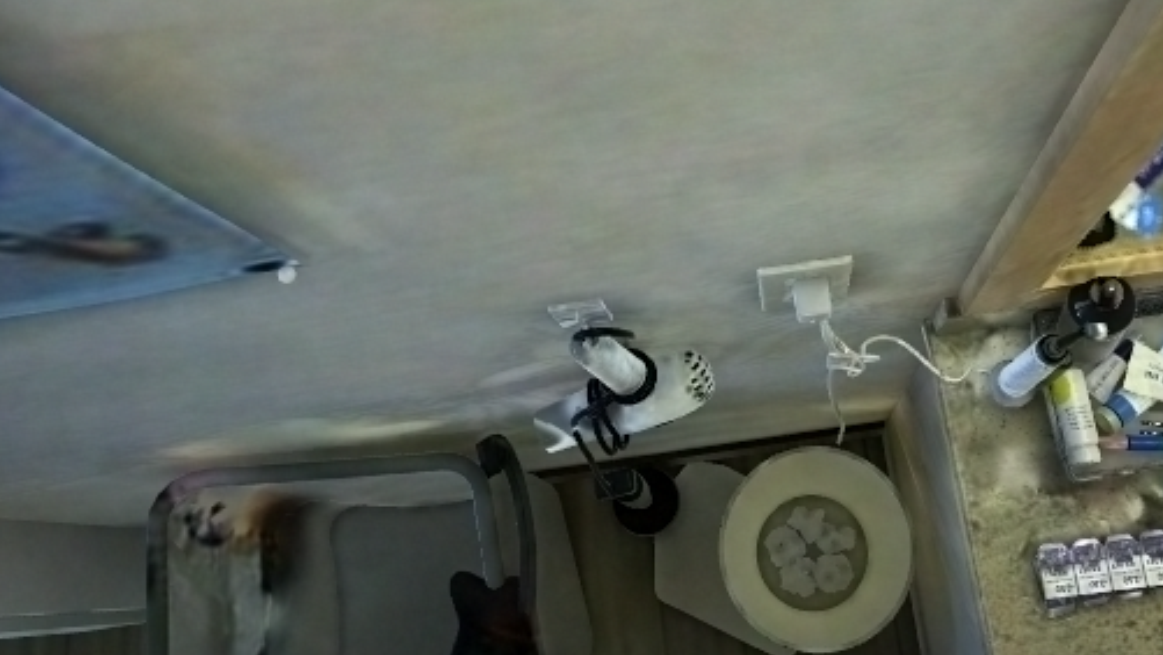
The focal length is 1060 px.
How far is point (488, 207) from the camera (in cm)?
58.5
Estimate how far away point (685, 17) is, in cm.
42.0
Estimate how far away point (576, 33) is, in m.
0.42
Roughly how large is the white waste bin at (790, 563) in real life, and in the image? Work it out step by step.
Physical size ≈ 26.5 cm
Edges: (818, 445), (818, 652)
Size in pixels = 652 − 445 = 207 px
